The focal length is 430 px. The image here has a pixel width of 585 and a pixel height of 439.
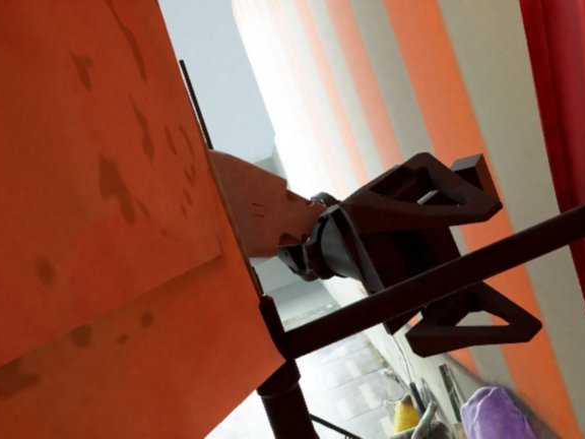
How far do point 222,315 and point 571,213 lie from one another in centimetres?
18.2

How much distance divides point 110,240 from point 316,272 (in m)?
0.254

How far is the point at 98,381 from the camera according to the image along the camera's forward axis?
14.9cm

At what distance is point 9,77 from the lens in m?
0.091

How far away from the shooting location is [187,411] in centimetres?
17.4

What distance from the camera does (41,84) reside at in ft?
0.336

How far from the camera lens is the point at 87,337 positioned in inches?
5.93

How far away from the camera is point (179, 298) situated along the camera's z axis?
18.9 cm

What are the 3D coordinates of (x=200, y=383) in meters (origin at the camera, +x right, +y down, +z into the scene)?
(-0.038, 0.069, 0.184)

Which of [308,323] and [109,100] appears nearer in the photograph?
[109,100]

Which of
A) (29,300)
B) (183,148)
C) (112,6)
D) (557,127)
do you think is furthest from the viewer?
(557,127)

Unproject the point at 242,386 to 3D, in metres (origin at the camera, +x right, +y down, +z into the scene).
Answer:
(-0.023, 0.077, 0.201)

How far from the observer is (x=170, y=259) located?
14.4 centimetres

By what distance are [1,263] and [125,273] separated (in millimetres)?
41

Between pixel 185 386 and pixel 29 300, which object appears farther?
pixel 185 386

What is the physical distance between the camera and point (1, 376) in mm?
124

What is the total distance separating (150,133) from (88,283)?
3.47 inches
